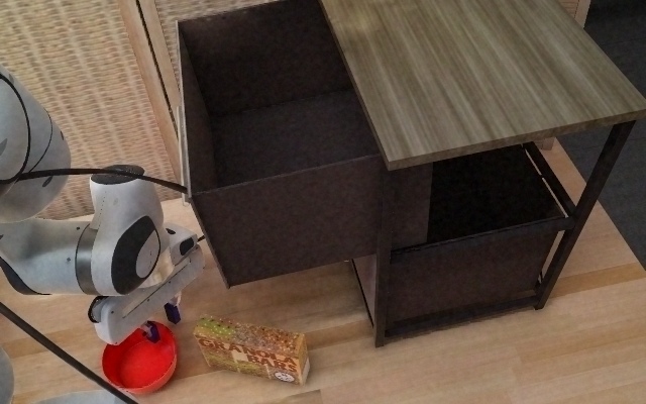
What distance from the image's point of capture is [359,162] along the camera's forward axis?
2.125ft

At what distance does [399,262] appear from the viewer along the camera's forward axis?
2.588 feet

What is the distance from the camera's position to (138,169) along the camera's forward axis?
79.2 centimetres

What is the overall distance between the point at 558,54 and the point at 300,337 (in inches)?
20.30

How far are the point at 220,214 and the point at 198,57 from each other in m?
0.336

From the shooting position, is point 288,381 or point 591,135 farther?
point 591,135

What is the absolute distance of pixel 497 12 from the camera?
0.761 meters

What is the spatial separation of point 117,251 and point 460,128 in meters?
0.432

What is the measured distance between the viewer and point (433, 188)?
113.2cm

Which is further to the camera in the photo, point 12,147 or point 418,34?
point 418,34

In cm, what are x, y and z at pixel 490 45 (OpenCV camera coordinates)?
(20.5, -19.1, 71.8)

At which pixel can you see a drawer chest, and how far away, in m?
(446, 224), 1.077 m

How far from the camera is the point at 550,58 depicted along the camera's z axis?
698mm

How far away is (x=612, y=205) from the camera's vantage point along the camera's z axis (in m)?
2.130

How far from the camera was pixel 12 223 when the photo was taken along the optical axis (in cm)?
67.6

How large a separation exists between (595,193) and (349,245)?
1.075 ft

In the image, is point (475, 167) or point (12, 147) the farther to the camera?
point (475, 167)

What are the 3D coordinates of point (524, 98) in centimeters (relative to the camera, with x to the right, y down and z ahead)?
(22.5, -11.6, 65.6)
